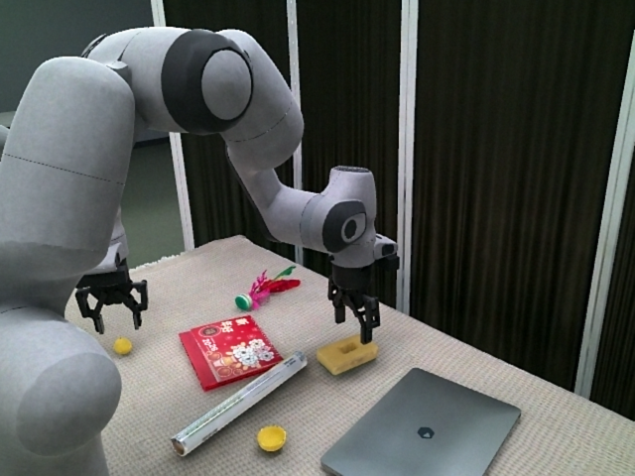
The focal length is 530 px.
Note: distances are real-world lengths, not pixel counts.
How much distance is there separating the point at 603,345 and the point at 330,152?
3.106ft

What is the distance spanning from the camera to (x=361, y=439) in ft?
2.792

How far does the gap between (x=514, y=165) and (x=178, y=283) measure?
36.19 inches

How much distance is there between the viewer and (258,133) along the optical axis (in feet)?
2.187

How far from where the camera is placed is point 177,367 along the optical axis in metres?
1.078

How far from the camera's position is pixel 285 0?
1.617 m

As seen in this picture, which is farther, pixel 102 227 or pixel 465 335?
pixel 465 335

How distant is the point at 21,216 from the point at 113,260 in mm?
525

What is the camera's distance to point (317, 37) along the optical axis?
1.617 metres

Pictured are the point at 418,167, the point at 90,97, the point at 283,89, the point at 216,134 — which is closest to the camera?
the point at 90,97

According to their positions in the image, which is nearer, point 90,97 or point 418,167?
point 90,97

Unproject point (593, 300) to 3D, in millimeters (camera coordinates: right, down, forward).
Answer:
(672, 153, 1284)

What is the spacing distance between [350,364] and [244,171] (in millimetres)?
462

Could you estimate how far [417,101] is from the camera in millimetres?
1361

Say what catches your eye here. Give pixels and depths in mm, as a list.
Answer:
- colourful shuttlecock [268, 286]: 1344 mm
- red desk calendar [230, 358]: 1069 mm

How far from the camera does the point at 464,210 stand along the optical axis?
138.6 centimetres

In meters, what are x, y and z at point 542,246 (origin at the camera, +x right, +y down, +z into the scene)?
(0.553, 0.021, 1.299)

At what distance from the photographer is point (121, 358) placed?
3.654 ft
